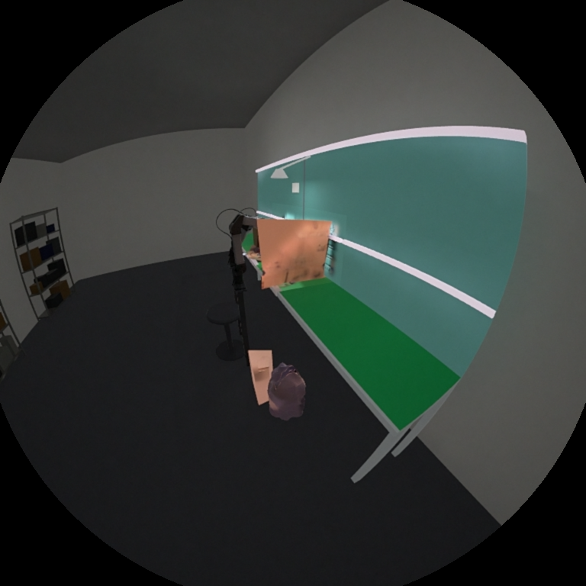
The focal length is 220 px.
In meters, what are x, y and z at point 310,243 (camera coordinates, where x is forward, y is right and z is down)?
(1.333, 0.108, -0.310)

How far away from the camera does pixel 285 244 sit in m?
1.253

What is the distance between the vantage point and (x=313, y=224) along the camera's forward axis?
4.171 ft

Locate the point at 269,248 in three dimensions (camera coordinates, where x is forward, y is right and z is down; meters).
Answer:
(1.219, -0.134, -0.257)

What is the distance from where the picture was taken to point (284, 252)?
1274 mm

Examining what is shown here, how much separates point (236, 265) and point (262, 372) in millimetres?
696

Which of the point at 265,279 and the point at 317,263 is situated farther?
the point at 317,263

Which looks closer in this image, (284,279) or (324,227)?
(324,227)

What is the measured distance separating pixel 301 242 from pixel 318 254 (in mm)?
177

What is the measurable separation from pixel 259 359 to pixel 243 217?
910 mm

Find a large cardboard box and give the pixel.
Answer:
[279, 251]

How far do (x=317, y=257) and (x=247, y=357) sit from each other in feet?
3.213

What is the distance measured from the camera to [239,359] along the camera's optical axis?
181.0cm

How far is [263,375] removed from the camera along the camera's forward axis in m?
1.295

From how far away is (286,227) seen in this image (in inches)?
47.33

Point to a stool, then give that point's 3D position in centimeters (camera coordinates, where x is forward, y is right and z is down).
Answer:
[232, 346], at (187.3, -55.3, 49.1)

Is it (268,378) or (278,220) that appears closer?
(278,220)

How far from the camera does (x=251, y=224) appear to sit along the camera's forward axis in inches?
49.95

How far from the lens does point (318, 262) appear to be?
1446 mm
